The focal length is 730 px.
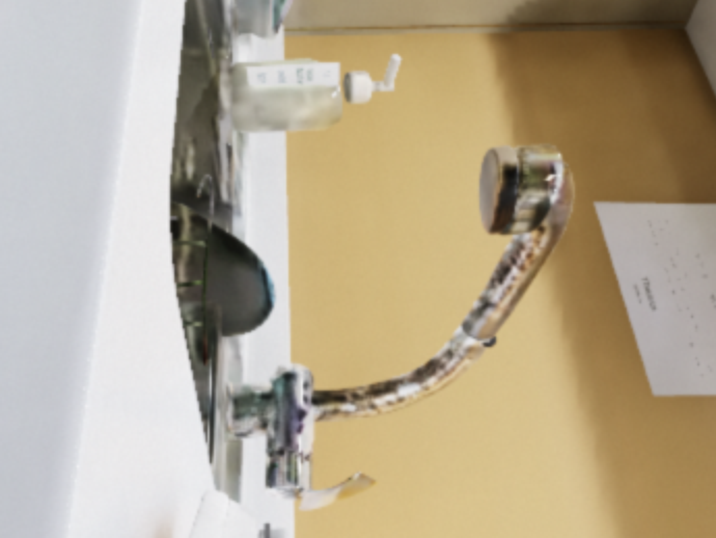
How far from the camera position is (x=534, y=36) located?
1.323 meters

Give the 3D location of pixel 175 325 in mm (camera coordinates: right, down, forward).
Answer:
(-64, 21, 246)

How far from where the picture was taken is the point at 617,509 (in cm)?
78.8

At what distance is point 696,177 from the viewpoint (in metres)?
1.134

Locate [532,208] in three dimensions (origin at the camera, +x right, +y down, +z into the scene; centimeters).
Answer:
(11.3, -3.3, 54.4)

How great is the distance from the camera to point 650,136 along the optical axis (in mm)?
1184

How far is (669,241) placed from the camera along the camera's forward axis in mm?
1048

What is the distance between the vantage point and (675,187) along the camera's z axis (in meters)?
1.117

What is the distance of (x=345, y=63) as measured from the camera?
4.097ft

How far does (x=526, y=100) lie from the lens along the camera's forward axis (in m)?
1.218
